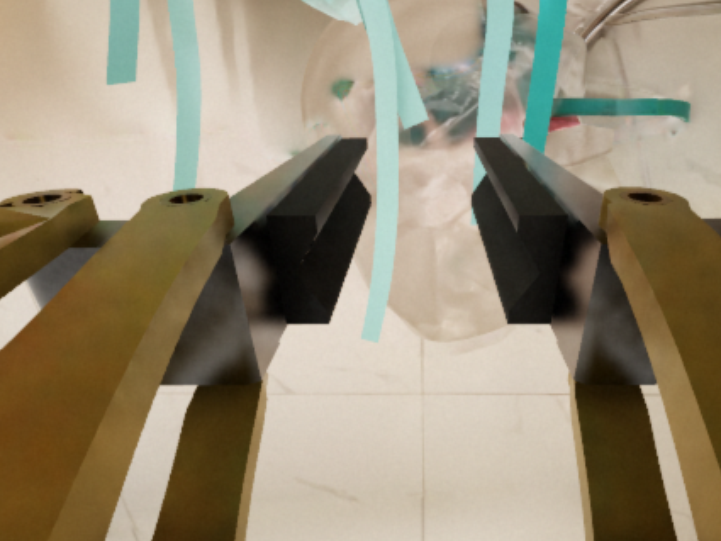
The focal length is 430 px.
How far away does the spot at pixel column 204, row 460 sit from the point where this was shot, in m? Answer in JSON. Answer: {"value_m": 0.055}
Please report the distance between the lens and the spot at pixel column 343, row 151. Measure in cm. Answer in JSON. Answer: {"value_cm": 11.0}
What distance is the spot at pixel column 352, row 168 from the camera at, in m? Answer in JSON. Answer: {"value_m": 0.100}
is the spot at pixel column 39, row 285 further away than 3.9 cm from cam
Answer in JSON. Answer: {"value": true}
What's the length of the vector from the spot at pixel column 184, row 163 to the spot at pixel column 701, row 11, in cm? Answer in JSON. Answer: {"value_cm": 40.1}
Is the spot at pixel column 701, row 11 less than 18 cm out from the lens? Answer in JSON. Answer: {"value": false}
